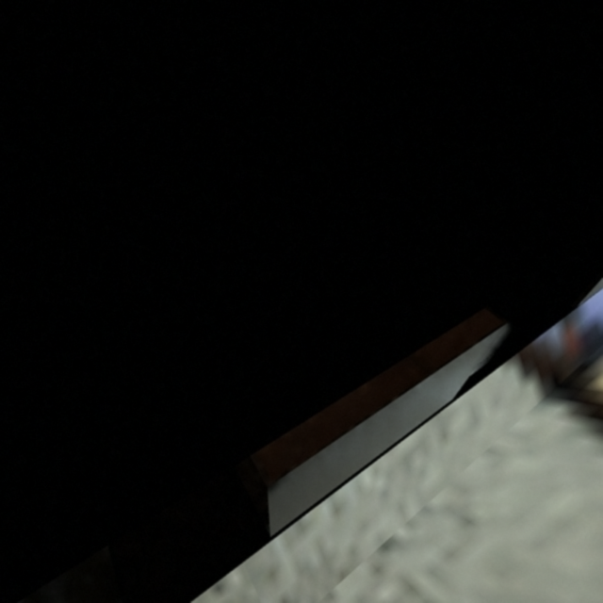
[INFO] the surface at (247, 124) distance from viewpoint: 22.3 centimetres
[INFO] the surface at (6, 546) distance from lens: 35.6 centimetres
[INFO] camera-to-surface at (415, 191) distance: 37.5 centimetres
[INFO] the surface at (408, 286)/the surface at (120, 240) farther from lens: The surface at (408, 286)
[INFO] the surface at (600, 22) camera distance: 37.4 centimetres
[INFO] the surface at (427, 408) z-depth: 126.9 centimetres
